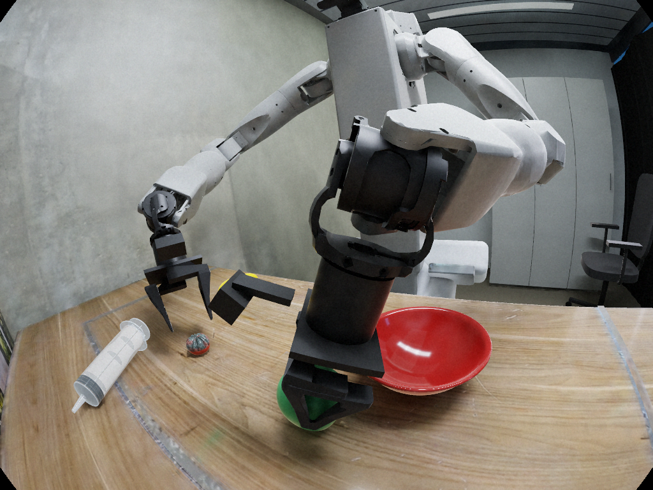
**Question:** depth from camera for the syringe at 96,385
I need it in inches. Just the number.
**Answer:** 9.6

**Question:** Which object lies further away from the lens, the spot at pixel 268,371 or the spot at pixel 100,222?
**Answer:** spot at pixel 100,222

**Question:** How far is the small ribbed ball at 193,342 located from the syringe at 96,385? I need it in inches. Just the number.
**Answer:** 6.9

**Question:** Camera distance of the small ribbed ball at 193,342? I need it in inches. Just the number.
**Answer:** 14.8

